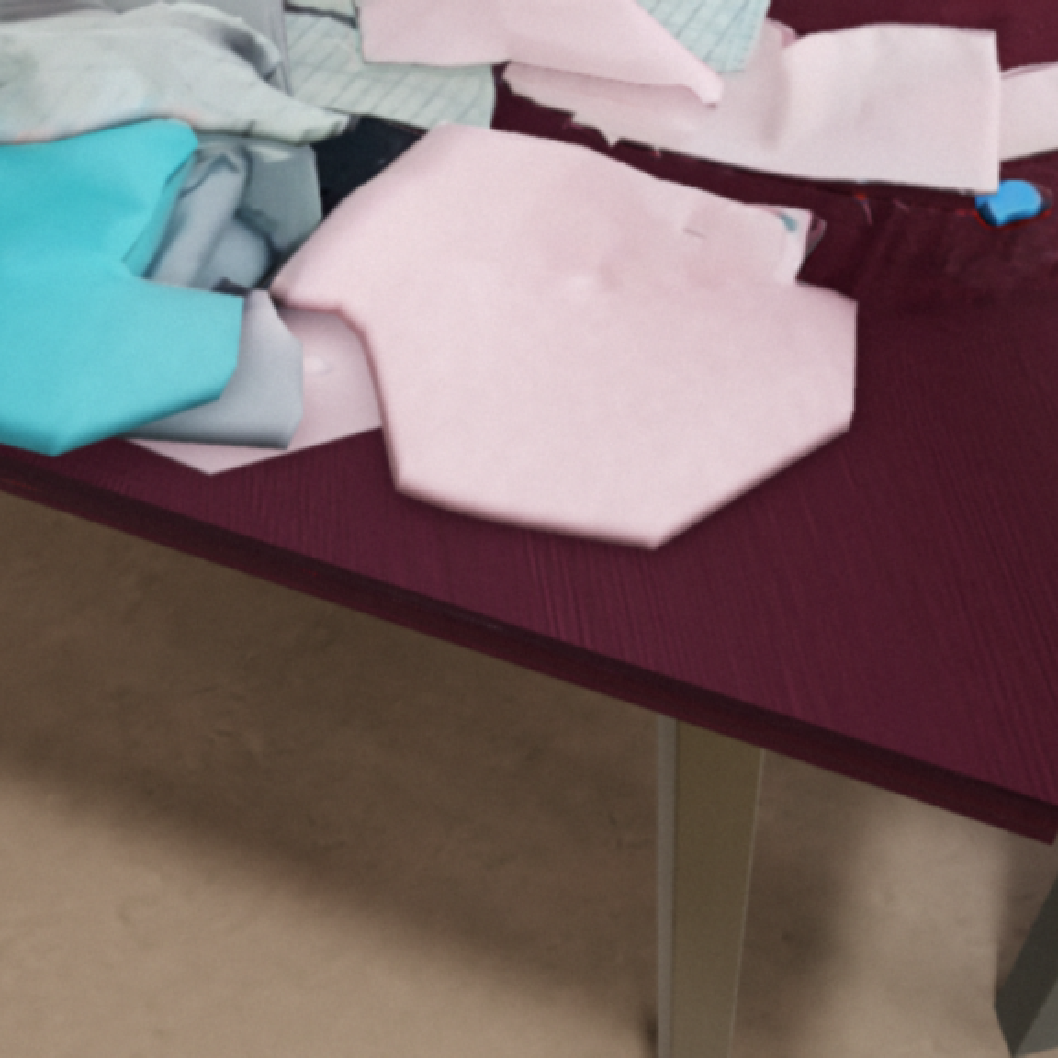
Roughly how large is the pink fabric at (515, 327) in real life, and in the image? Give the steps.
Actual size ≈ 26.1 cm
Endpoints: (281, 269), (852, 412)
Size in pixels = √((852 - 281)² + (412 - 269)²) = 589 px
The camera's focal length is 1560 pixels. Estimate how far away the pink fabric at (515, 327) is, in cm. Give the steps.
Depth = focal length · actual size / size in pixels = 1560 · 26.1 / 589 = 69.1 cm
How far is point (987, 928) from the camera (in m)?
1.412
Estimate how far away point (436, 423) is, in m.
0.650
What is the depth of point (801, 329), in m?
0.689
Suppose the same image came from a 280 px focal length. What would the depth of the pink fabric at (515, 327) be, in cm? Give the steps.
Depth = focal length · actual size / size in pixels = 280 · 26.1 / 589 = 12.4 cm
